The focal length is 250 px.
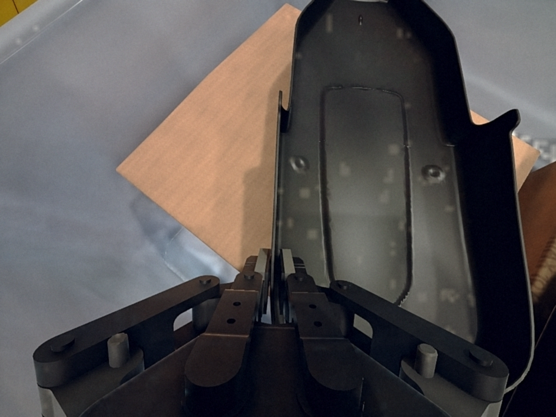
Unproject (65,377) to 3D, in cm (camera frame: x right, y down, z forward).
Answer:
(-5.4, 4.3, 6.4)

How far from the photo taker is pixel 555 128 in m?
0.244

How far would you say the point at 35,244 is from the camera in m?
0.222

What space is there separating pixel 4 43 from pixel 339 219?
0.803 feet

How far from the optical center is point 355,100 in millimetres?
210

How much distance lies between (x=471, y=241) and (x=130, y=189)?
335mm

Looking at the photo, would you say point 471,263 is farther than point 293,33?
No

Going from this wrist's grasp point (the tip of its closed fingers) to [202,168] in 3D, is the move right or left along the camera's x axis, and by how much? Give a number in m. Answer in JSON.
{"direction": "left", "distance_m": 0.067}

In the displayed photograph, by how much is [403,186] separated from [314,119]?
87 mm

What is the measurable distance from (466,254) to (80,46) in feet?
1.018

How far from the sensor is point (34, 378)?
0.424ft

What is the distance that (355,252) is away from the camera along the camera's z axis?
0.575 feet

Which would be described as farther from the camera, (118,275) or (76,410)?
(118,275)

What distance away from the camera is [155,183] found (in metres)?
0.230

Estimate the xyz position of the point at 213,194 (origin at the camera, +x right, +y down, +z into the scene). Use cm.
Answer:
(-5.8, -1.2, 22.6)

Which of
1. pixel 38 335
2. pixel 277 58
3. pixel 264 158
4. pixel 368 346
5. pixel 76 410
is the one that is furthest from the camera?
pixel 277 58

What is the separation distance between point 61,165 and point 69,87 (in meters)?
0.069

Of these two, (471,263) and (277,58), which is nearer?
(471,263)

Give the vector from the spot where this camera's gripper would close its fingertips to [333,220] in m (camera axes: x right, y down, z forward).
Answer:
(0.042, -0.027, 0.031)

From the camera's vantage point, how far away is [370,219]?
18.3cm

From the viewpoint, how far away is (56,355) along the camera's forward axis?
0.064 meters

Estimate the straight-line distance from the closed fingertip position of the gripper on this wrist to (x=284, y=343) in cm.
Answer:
7.8

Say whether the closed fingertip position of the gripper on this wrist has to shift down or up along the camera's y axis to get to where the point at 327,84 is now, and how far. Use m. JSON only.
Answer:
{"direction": "up", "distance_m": 0.142}

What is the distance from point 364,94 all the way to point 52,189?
28.7 centimetres

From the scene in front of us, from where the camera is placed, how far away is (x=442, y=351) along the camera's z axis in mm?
72

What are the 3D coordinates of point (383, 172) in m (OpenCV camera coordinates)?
(0.081, -0.027, 0.193)

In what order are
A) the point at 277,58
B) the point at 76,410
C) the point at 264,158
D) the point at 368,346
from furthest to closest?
1. the point at 277,58
2. the point at 264,158
3. the point at 368,346
4. the point at 76,410
